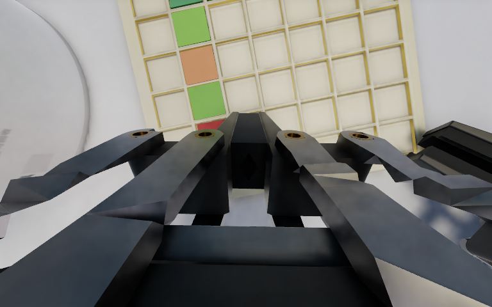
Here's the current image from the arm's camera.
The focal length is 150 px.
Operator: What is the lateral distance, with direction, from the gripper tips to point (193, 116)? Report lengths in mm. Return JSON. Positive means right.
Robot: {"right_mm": -45}
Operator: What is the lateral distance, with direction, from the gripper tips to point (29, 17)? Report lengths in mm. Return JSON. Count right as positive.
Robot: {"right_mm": -153}
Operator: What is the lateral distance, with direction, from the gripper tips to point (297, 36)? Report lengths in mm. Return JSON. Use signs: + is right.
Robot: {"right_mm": 39}
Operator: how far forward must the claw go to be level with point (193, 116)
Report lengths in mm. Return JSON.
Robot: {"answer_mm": 19}
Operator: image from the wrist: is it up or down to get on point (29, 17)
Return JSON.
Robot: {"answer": "up"}
